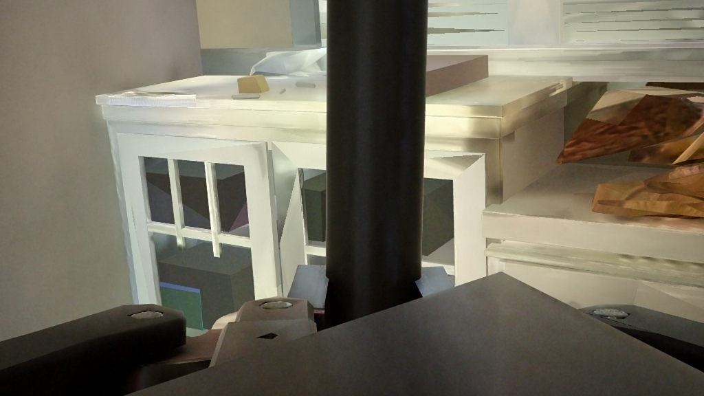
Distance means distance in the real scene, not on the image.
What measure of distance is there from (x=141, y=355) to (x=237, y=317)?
0.015 metres

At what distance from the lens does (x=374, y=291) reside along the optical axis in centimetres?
14.9

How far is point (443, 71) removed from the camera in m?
1.774

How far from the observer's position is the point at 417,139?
14.8 centimetres

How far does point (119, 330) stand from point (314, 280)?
4.9 cm

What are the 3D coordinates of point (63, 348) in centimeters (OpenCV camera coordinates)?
(-3.7, 1.9, 10.2)

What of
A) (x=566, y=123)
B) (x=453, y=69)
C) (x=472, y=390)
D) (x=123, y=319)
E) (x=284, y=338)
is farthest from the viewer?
(x=566, y=123)

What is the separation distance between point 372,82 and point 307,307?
0.044 meters

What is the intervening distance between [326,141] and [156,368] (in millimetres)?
57

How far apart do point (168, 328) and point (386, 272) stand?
0.048 m

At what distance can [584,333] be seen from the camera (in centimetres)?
3.4

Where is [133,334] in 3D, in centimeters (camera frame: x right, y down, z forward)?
(-3.0, 1.9, 11.0)

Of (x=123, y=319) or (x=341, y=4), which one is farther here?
(x=341, y=4)

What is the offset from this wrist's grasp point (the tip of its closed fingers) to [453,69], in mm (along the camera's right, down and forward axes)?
(224, -314, 1643)

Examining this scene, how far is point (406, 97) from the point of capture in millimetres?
145

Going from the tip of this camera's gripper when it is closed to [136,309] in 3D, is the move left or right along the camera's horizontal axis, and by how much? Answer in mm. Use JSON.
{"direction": "left", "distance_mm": 37}

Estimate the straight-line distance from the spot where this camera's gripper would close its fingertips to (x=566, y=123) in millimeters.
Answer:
1882

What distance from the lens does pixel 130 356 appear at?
0.361 feet

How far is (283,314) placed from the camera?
11.9cm

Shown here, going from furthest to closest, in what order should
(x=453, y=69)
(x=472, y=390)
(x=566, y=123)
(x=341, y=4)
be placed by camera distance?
(x=566, y=123)
(x=453, y=69)
(x=341, y=4)
(x=472, y=390)

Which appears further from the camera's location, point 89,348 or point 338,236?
point 338,236

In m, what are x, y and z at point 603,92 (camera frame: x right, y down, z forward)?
(0.595, -0.249, 1.901)

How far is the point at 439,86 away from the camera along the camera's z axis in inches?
69.63

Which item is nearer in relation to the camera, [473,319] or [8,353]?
[473,319]

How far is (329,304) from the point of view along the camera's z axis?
15.4cm

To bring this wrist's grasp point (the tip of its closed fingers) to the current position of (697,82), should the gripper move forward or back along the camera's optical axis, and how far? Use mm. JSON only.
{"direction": "forward", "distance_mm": 1622}
